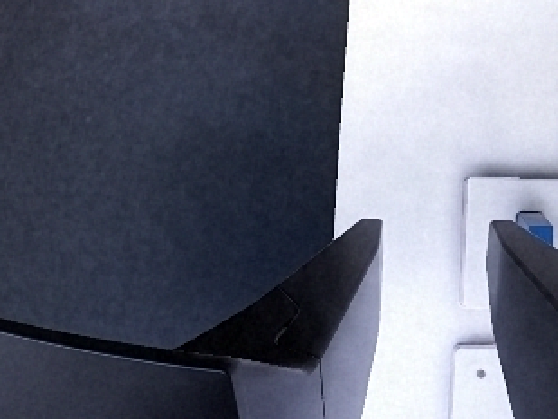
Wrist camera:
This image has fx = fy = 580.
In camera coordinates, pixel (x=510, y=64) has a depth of 21.9 cm.
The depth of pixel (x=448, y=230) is 21.8 cm.
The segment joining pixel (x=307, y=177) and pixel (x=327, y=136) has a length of 1.9 cm.
